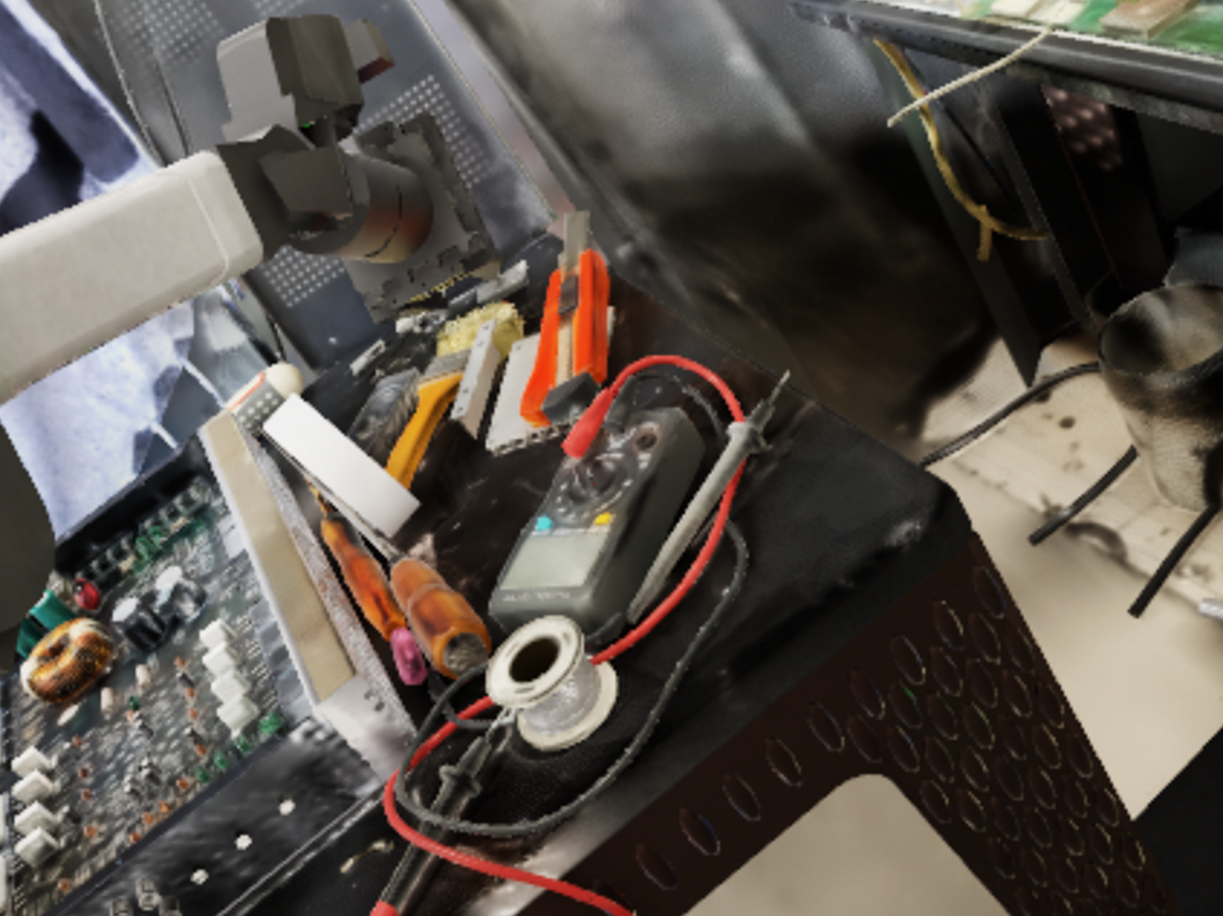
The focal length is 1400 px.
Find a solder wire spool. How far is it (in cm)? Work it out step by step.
Position in the image: (521, 680)
Edges: (511, 632), (592, 733)
Size in the image = √((592 - 511)² + (733 - 632)²) = 129 px
True size ≈ 5.4 cm
Distance from the camera = focal length × true size / size in the image = 1400 × 5.4 / 129 = 58.6 cm
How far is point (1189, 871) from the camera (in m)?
0.781
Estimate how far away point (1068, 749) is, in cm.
62.7
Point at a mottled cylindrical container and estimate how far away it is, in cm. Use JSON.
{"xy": [1221, 411], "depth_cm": 90.1}
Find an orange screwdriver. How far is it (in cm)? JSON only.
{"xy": [342, 544], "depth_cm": 73.6}
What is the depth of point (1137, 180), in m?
0.979
